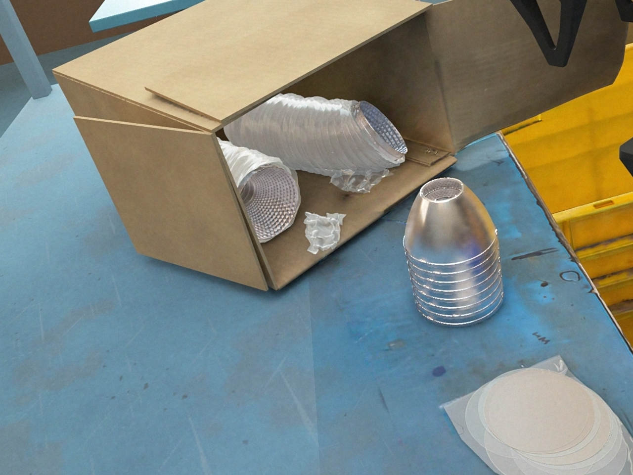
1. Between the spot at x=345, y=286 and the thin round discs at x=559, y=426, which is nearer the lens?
thin round discs at x=559, y=426
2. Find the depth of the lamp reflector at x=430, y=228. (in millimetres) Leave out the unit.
493
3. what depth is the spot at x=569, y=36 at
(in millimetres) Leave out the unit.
492
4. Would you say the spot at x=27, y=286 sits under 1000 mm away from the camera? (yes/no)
Yes
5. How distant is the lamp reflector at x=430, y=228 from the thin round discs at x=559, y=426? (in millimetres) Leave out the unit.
157
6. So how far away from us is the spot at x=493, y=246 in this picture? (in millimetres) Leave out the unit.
504
